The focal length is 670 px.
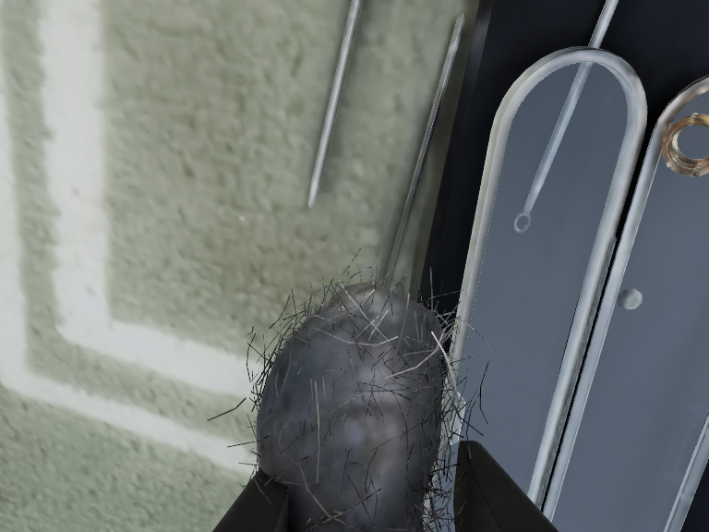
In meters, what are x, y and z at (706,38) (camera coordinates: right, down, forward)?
(0.061, -0.039, 0.117)

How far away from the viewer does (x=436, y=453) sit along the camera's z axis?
0.091 metres

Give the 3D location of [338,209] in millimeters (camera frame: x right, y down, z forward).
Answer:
(-4, -13, 160)

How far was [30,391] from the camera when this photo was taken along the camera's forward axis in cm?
21.9

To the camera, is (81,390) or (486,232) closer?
(486,232)

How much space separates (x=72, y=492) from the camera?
0.231 m

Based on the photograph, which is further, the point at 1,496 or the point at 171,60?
the point at 1,496

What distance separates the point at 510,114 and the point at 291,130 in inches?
2.33

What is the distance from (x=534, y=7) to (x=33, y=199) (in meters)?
0.141

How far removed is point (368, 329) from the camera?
9.4 cm

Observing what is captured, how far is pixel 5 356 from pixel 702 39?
0.687 feet

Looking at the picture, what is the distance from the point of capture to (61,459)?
22.7 centimetres

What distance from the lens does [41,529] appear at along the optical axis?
24.4 cm

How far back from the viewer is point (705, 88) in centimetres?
11.3

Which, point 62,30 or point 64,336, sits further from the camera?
point 64,336

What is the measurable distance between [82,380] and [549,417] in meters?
0.141

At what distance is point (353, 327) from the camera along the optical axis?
0.094 m
